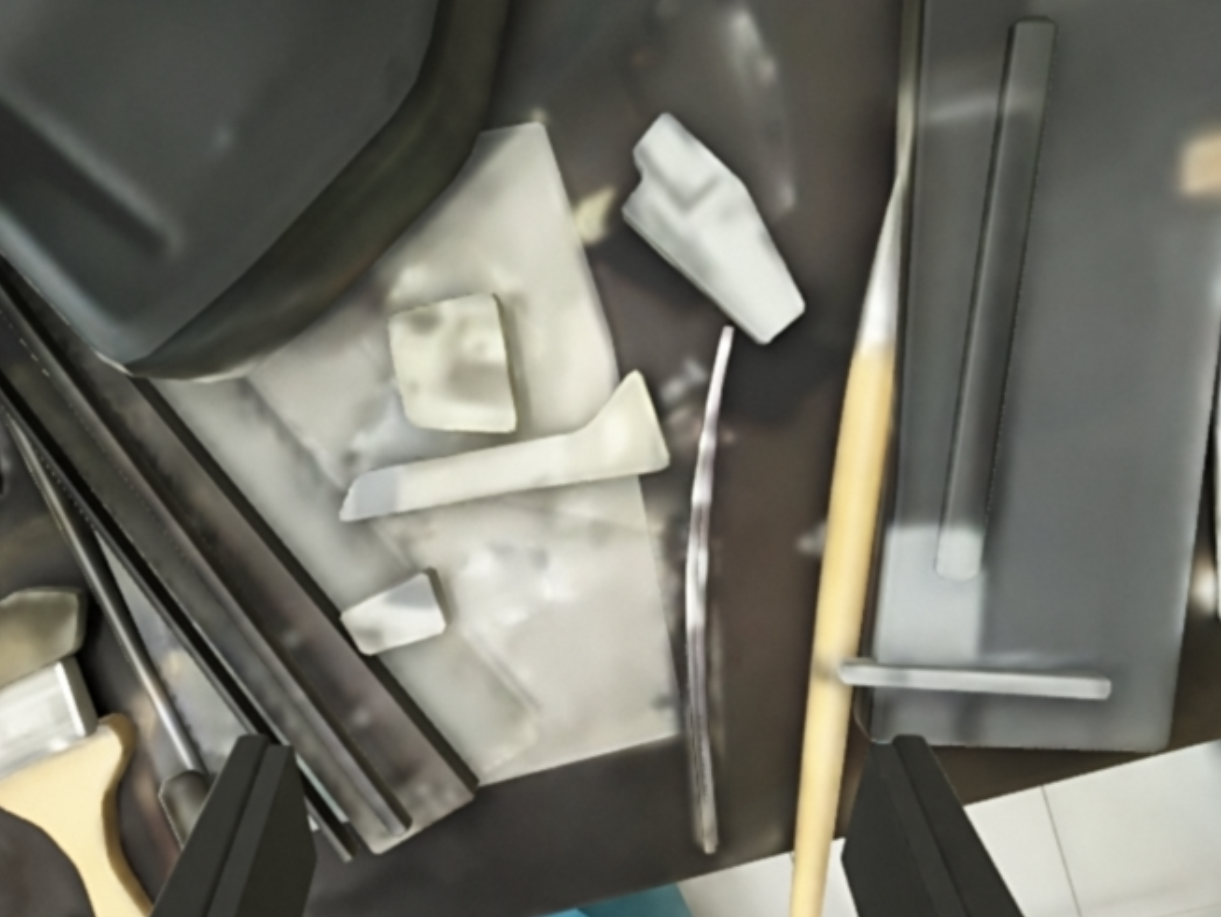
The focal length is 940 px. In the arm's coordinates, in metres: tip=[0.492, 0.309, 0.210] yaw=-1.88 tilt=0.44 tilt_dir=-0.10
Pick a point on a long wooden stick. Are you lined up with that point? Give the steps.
Long wooden stick: pixel (813, 809)
Spot straight below the gripper: (621, 561)
Error right in the image ≈ 0.066 m
Error up in the image ≈ -0.082 m
Image right, in the arm's axes = (cos(yaw), sin(yaw)) = (cos(-1.88), sin(-1.88)) = (-0.304, -0.953)
Image up, in the arm's axes = (-sin(yaw), cos(yaw)) = (0.953, -0.304)
Move = error right × image right + error up × image up = 0.066 × (-0.304, -0.953) + (-0.082) × (0.953, -0.304) = (-0.098, -0.038) m
Target = tip + move = (0.492, 0.309) + (-0.098, -0.038) = (0.394, 0.271) m
Distance to move = √((-0.098)² + (-0.038)²) = 0.105 m
Lined up (within 0.02 m)? 0.105 ≥ 0.02, so no
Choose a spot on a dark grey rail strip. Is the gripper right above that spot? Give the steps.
Dark grey rail strip: pixel (333, 678)
Spot straight below the gripper: (621, 561)
Error right in the image ≈ -0.099 m
Error up in the image ≈ -0.040 m
Image right, in the arm's axes = (cos(yaw), sin(yaw)) = (cos(-1.88), sin(-1.88)) = (-0.304, -0.953)
Image up, in the arm's axes = (-sin(yaw), cos(yaw)) = (0.953, -0.304)
Move = error right × image right + error up × image up = -0.099 × (-0.304, -0.953) + (-0.040) × (0.953, -0.304) = (-0.008, 0.107) m
Target = tip + move = (0.492, 0.309) + (-0.008, 0.107) = (0.484, 0.416) m
Distance to move = √((-0.008)² + 0.107²) = 0.107 m
Lined up (within 0.02 m)? 0.107 ≥ 0.02, so no
